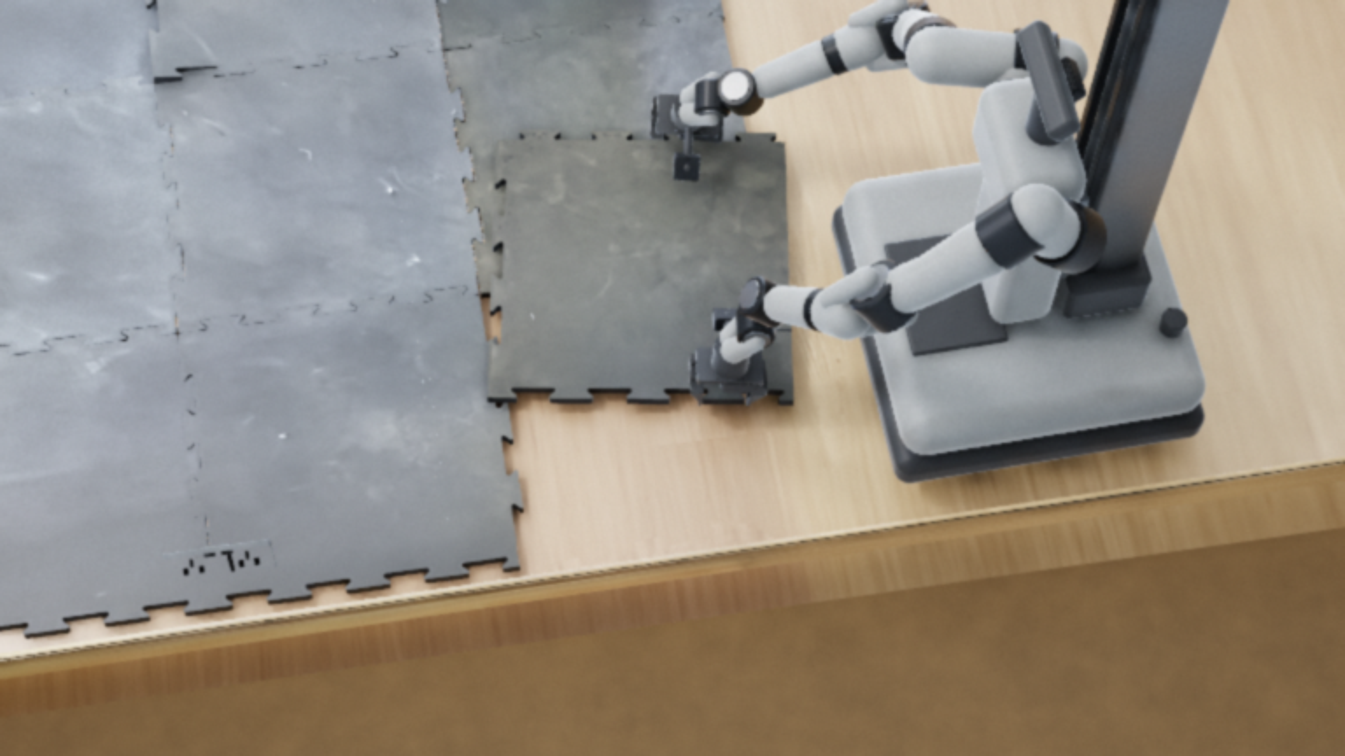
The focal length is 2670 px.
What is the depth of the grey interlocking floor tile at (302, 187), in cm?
433.5
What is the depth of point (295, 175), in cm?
436.9
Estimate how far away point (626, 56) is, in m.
4.496
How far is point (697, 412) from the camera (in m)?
4.199
